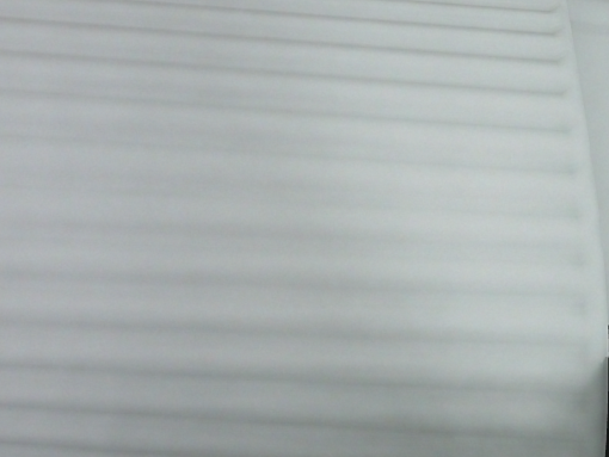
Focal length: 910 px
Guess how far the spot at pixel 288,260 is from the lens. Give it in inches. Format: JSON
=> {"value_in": 2.7}
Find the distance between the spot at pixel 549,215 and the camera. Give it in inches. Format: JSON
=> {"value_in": 2.8}
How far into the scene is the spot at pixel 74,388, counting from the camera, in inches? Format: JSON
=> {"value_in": 2.8}
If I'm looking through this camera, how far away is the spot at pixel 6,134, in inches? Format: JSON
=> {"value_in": 2.7}
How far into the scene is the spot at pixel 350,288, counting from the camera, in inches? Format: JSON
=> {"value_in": 2.7}
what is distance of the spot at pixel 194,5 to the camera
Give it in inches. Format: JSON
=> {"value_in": 3.1}
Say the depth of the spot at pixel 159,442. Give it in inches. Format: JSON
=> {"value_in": 2.9}
